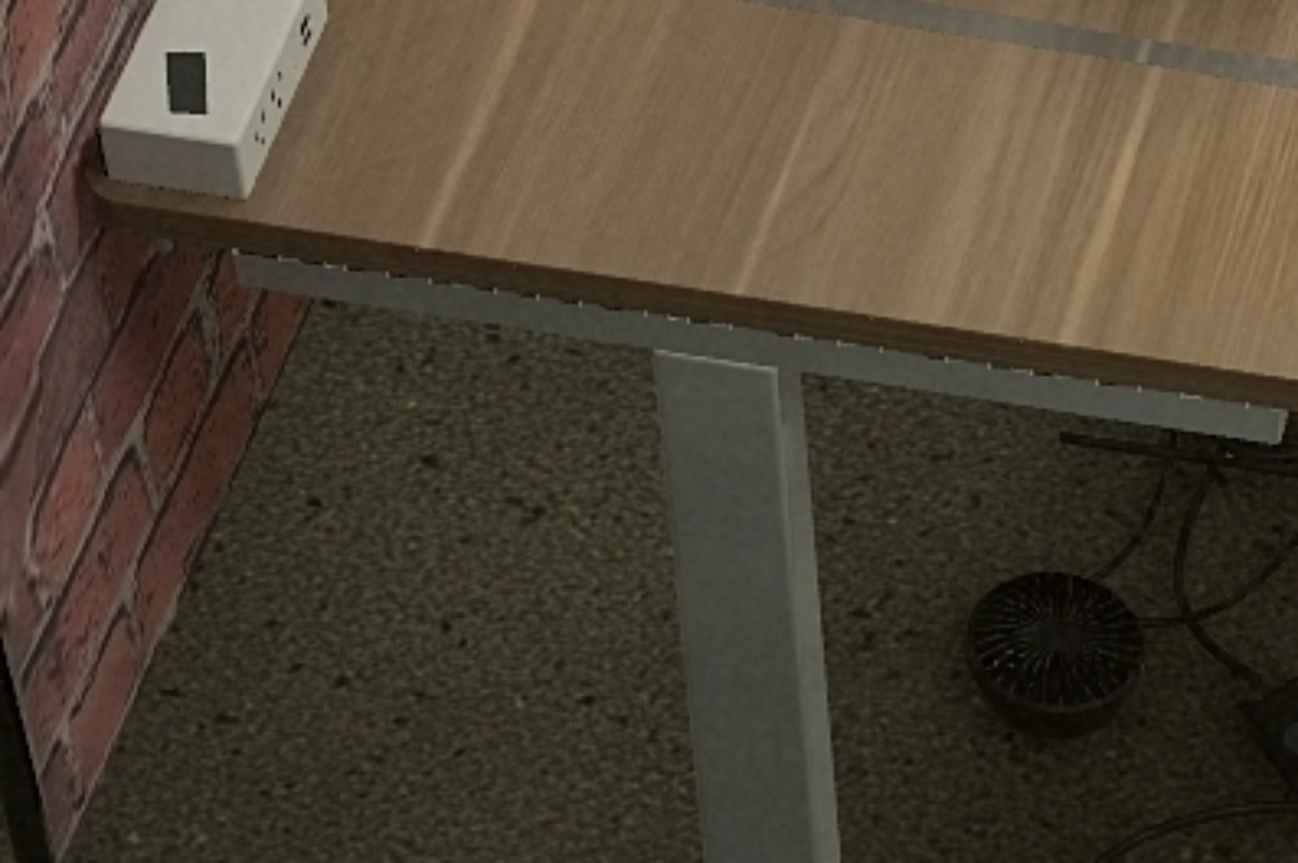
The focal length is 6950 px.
Q1. Compared to 0.072 m, is the small floor fan wider?
A1. Yes

Q2. I want to know how far the white power outlet box at (178, 129) is from the camera. Give it in m.
A2. I'd say 3.54 m.

Q3. Camera distance of the small floor fan, in m?
A3. Roughly 4.46 m from the viewpoint.

